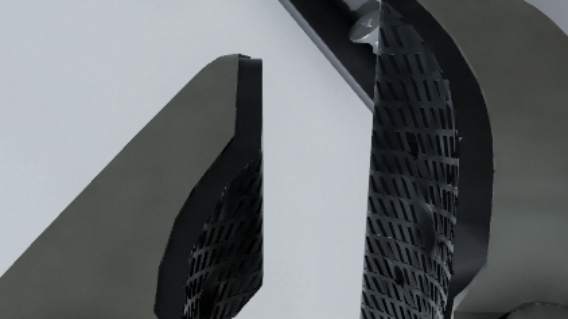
From the lens, the surface at [109, 284] is about 101 mm away.
From the lens, the surface at [88, 273] is about 102 mm away.
From the lens, the surface at [146, 267] is about 102 mm away.
From the lens, the surface at [111, 107] is about 208 mm away.
From the lens, the surface at [364, 194] is about 204 mm away.
From the lens, the surface at [50, 183] is about 222 mm away.
